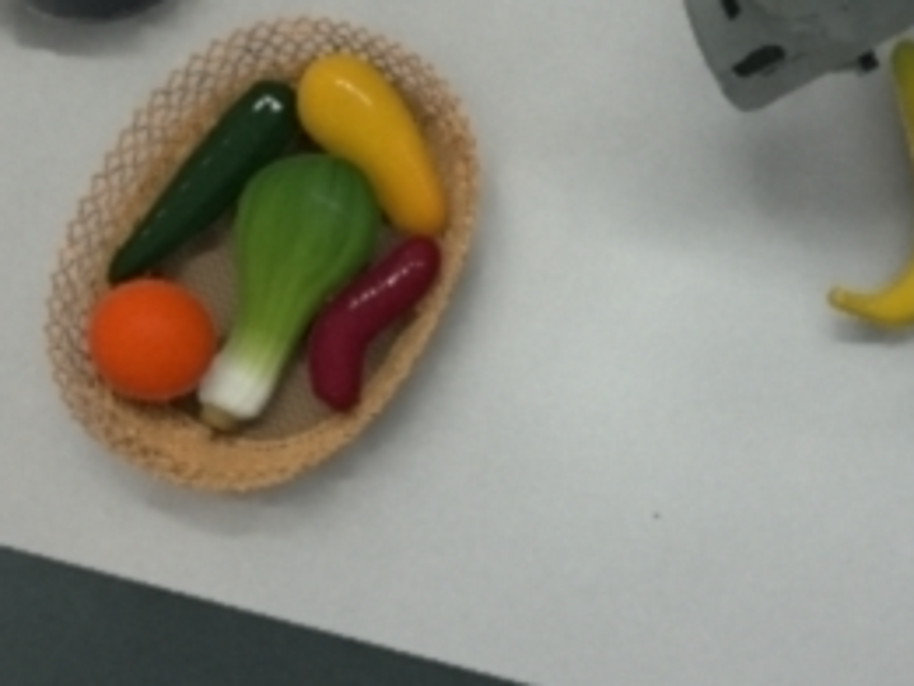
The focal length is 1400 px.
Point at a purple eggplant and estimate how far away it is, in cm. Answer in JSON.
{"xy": [369, 313], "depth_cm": 86.6}
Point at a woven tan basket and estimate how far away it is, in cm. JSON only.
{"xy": [183, 442], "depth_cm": 87.5}
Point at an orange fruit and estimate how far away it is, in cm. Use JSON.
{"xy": [180, 341], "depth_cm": 83.6}
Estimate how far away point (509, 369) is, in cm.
89.7
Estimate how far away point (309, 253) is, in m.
0.852
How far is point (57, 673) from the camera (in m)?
1.604
